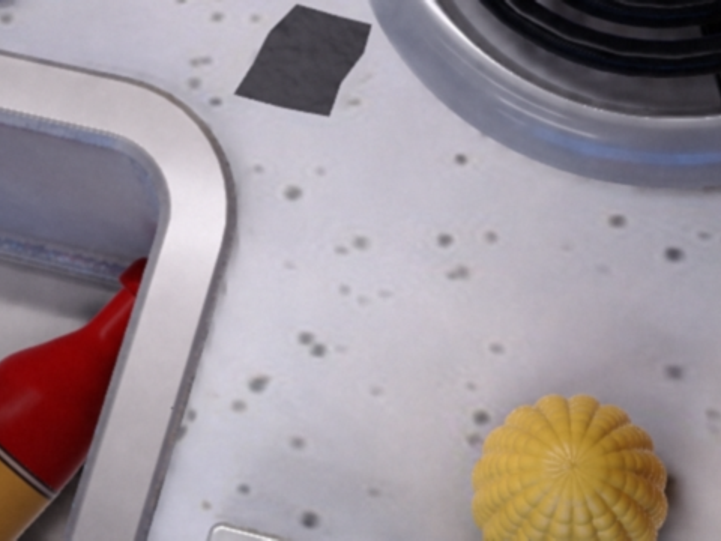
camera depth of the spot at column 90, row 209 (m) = 0.409
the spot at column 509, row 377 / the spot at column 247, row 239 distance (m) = 0.062
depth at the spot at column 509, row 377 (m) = 0.346
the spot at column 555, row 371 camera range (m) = 0.346
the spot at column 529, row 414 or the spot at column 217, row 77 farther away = spot at column 217, row 77
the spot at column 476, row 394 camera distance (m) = 0.346
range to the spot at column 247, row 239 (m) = 0.359
